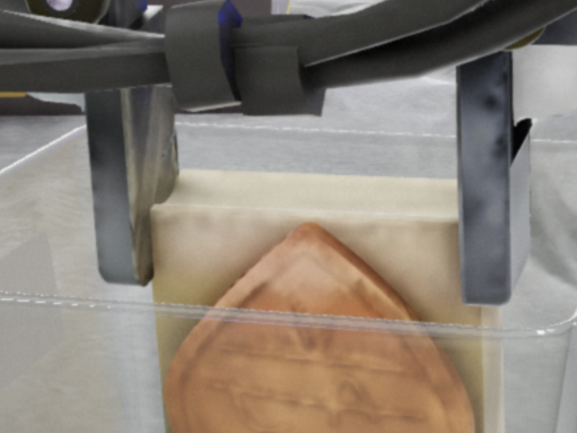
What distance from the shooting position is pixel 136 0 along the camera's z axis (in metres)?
0.294

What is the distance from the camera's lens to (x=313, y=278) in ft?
0.960

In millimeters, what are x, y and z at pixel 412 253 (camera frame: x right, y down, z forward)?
(18, 5, 291)

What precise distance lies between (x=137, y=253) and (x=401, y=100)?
0.443m

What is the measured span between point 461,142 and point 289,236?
31mm

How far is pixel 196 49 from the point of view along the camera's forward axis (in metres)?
0.199

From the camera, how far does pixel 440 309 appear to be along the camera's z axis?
0.293 metres

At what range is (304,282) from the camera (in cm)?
29.3

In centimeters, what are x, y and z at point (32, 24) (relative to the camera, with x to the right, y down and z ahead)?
(-2.7, -2.0, 20.9)

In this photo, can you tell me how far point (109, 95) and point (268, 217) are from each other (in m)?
0.030

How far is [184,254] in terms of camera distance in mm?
301

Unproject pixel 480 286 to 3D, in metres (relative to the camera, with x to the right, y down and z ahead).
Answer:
(0.027, 0.010, 0.283)

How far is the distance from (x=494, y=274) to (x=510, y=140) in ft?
0.064

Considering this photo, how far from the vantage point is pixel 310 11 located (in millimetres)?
942

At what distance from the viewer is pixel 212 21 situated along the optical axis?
7.87 inches

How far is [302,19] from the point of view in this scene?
0.204 metres

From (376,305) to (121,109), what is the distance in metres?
0.047
